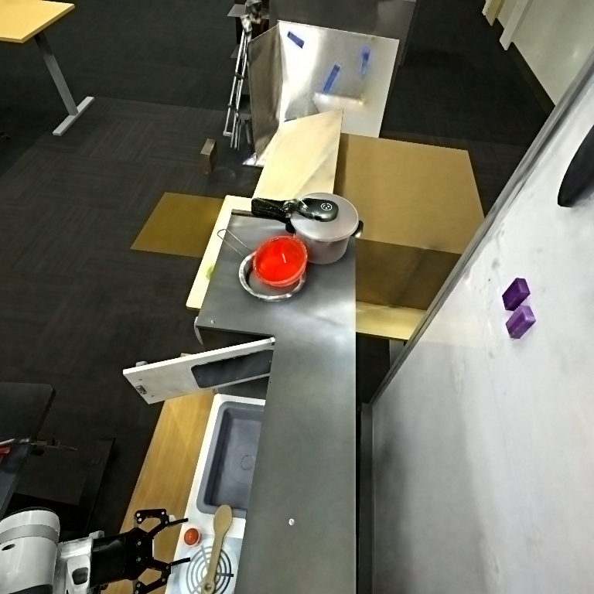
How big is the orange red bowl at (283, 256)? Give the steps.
Actual size ≈ 10.7 cm
Edges: (253, 261), (307, 261)
Size in the image = 307 - 253 = 54 px
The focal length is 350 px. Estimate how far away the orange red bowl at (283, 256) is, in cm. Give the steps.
Distance = focal length * actual size / size in the image = 350 * 10.7 / 54 = 69.4 cm
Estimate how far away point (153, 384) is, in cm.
64.9
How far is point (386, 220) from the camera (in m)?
1.162
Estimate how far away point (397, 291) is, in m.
1.283
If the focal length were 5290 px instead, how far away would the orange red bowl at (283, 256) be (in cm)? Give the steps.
Distance = focal length * actual size / size in the image = 5290 * 10.7 / 54 = 1048.2 cm
